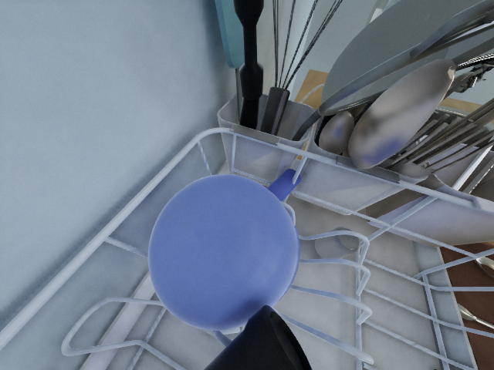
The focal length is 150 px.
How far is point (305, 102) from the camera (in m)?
0.423
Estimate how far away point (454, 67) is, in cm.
6.7
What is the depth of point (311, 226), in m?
0.214
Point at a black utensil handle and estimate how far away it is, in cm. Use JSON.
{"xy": [255, 69], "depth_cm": 10.4}
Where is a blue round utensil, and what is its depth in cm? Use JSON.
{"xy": [248, 260], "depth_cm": 7.6}
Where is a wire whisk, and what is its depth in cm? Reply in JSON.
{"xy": [270, 114], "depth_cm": 17.4}
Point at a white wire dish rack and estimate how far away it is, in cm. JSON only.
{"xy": [25, 315], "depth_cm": 6.6}
